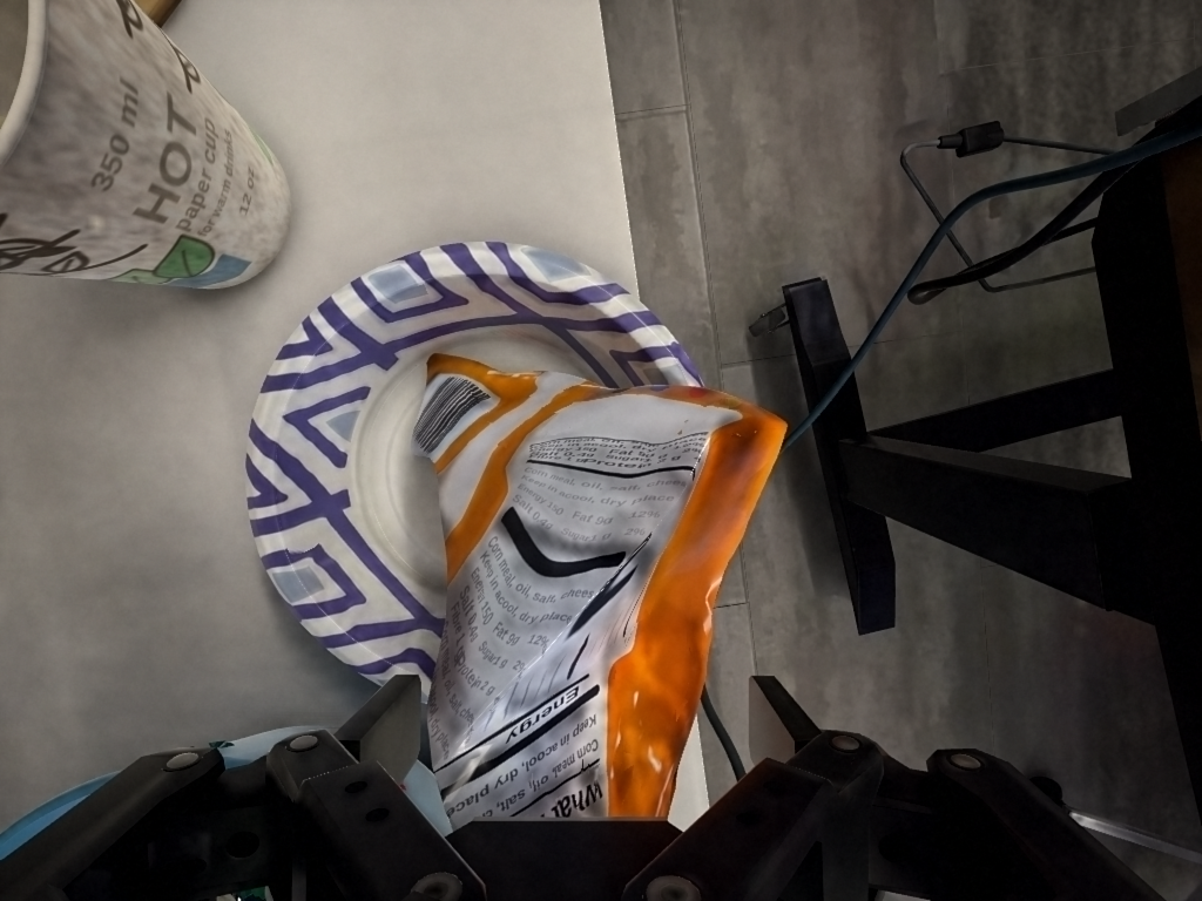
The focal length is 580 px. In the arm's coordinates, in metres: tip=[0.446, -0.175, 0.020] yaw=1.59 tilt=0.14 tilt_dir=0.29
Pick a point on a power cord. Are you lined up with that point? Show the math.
Power cord: at (1140, 150)
Where the gripper would land: (582, 650)
Offset right in the image ~ 0.310 m
Offset up in the image ~ 0.215 m
Image right, in the arm's axes = (cos(yaw), sin(yaw)) = (cos(1.59), sin(1.59)) = (-0.019, 1.000)
Image up, in the arm's axes = (-sin(yaw), cos(yaw)) = (-1.000, -0.019)
Move = offset right * image right + offset up * image up = 0.310 * (-0.019, 1.000) + 0.215 * (-1.000, -0.019) = (-0.221, 0.306) m
Target = tip + move = (0.446, -0.175) + (-0.221, 0.306) = (0.225, 0.131) m
Distance to move = sqrt((-0.221)**2 + 0.306**2) = 0.377 m
Lined up (within 0.02 m)? 0.377 >= 0.02, so no
